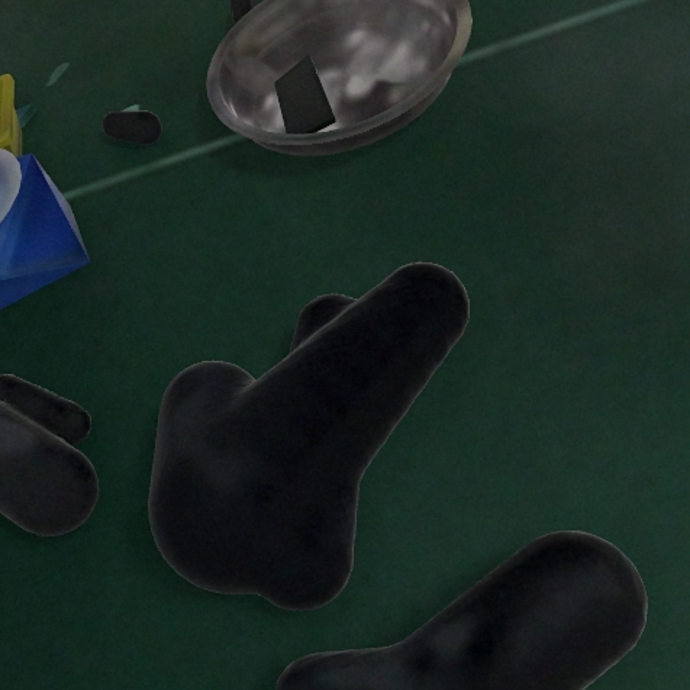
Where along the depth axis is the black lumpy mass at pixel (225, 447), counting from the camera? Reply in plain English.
36.0 cm from the camera.
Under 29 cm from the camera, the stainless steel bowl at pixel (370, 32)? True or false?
False
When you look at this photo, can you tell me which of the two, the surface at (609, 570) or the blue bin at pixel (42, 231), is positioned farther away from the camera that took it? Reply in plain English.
the blue bin at pixel (42, 231)
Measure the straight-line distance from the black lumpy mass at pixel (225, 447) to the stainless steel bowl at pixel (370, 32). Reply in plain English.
Close to 39.2 cm.
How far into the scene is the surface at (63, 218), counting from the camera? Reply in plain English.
Maybe 56.1 cm.
